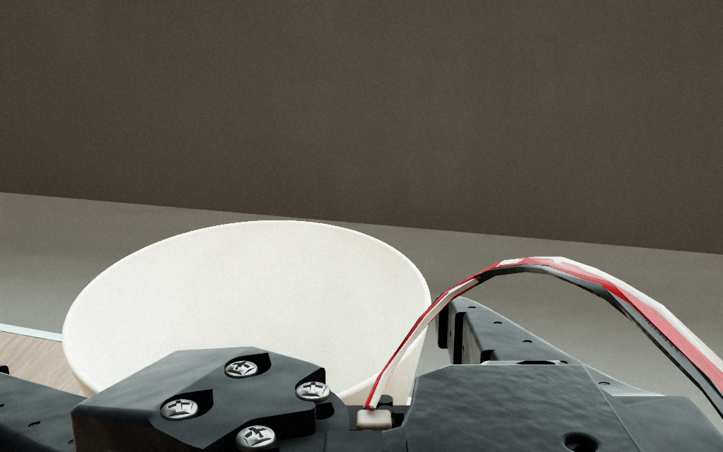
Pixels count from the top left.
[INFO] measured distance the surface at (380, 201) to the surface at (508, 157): 15.5 centimeters
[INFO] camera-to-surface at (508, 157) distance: 72.4 centimeters
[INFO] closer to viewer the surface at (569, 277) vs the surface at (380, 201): the surface at (569, 277)
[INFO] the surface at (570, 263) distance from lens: 5.8 centimeters
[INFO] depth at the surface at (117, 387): 7.9 centimeters
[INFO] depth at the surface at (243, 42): 73.4 centimeters
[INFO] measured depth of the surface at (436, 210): 76.9 centimeters
